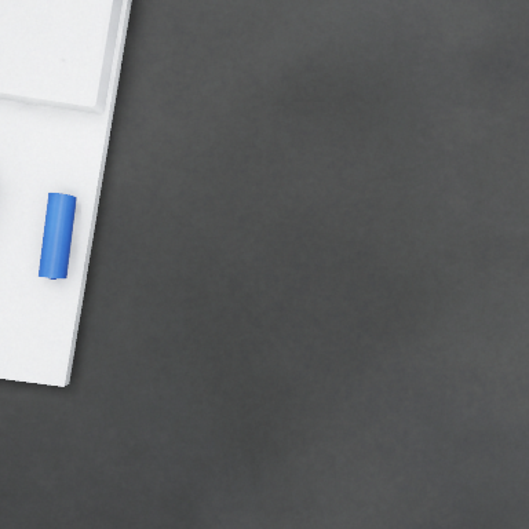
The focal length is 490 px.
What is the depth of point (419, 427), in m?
0.31
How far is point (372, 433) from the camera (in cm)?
31.2
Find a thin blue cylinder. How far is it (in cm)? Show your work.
Pixel: (57, 208)
Endpoints: (52, 279), (62, 192)
Size in the image = sqrt((62 - 52)^2 + (279 - 192)^2) = 88 px
Physical size ≈ 5.0 cm
Distance from the camera = focal length * physical size / size in the image = 490 * 5.0 / 88 = 27.8 cm
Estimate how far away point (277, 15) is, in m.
0.32
